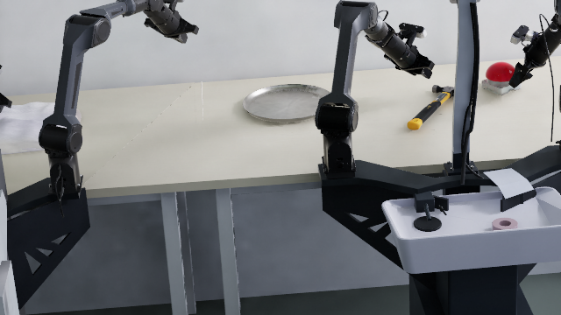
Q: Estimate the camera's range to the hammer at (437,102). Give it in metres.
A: 3.88
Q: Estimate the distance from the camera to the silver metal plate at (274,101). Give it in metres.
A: 4.00
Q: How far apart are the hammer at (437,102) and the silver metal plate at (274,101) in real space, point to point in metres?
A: 0.47
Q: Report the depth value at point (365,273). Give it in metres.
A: 4.49
